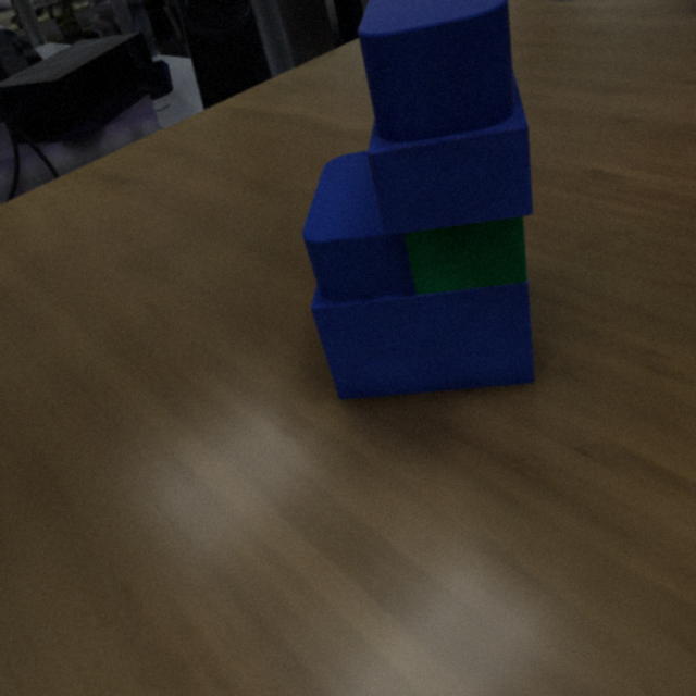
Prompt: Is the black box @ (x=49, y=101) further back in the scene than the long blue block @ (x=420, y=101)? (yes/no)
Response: yes

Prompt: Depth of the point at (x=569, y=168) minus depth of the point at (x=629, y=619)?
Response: The camera's distance to the point at (x=569, y=168) is greater than its distance to the point at (x=629, y=619) by 0.167 meters.

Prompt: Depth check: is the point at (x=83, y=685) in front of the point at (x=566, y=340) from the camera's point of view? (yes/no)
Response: yes

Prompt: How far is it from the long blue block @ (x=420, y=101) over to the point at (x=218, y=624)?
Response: distance from the long blue block @ (x=420, y=101) to the point at (x=218, y=624) is roughly 0.130 meters

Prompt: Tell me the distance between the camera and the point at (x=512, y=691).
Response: The camera's distance to the point at (x=512, y=691) comes out to 0.137 meters.

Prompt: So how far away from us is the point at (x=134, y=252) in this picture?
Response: Along the camera's viewing axis, the point at (x=134, y=252) is 0.344 meters out.

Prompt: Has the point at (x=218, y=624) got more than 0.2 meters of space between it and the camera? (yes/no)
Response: no

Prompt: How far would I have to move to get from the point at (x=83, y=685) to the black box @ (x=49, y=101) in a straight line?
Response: The point at (x=83, y=685) and the black box @ (x=49, y=101) sit about 0.477 meters from each other.

